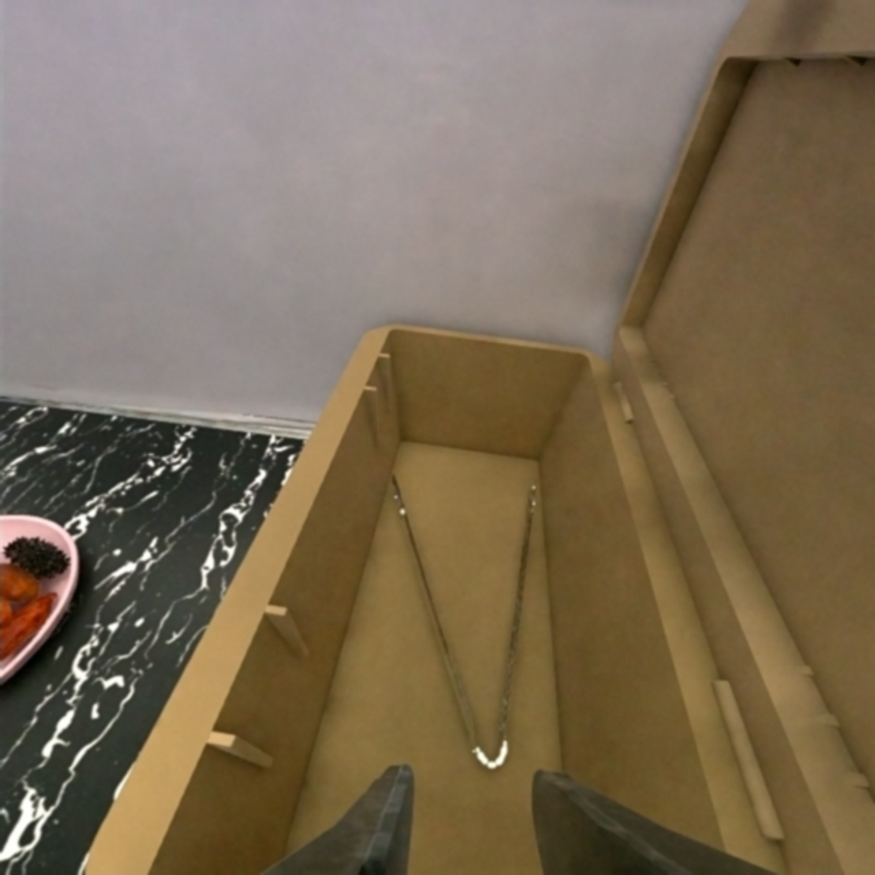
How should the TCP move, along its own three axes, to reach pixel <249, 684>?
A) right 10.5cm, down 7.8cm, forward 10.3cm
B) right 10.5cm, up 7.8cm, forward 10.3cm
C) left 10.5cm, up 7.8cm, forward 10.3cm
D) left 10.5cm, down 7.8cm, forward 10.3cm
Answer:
D)
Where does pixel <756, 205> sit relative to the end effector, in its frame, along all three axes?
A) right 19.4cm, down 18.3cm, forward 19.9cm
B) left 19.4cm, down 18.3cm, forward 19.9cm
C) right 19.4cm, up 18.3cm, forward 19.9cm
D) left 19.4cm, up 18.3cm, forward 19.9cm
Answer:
C)
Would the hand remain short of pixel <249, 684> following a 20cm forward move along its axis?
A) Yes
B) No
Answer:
B)
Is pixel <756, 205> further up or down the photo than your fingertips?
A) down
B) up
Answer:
B)
